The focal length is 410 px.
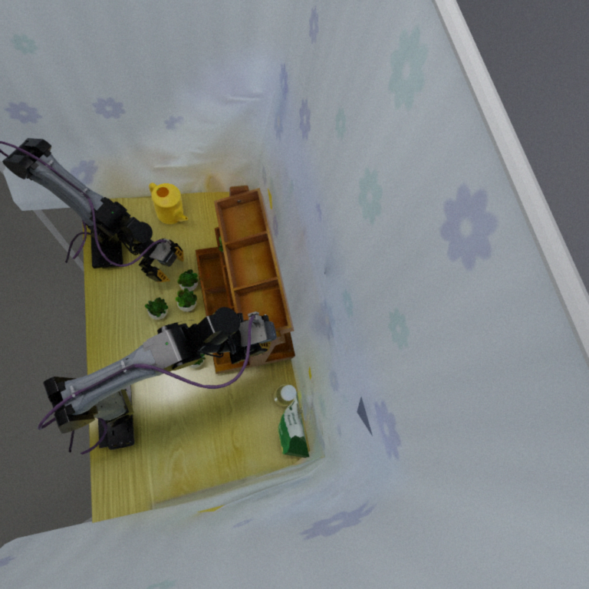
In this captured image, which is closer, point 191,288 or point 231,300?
point 231,300

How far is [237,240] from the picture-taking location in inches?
40.77

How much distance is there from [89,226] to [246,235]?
0.511 m

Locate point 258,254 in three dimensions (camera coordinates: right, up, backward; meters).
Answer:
(-0.096, 0.106, -1.064)

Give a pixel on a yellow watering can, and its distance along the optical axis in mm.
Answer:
(162, 200), 1319 mm

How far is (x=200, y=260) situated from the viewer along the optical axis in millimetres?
1392

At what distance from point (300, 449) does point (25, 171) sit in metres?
1.049

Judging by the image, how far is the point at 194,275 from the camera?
1319 millimetres

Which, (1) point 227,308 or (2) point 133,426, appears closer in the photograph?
(1) point 227,308

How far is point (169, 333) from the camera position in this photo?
0.784m

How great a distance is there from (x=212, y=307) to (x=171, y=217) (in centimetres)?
34.1

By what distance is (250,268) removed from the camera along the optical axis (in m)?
1.057

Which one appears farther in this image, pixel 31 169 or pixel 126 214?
pixel 126 214

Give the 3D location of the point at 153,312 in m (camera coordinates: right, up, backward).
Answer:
(-0.438, -0.056, -1.256)

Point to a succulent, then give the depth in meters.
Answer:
(157,308), 1.256 meters

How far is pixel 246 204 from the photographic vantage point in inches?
43.61

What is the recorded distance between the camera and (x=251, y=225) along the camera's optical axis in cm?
108.8

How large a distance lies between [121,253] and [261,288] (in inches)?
22.92

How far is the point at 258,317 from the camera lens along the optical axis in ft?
2.791
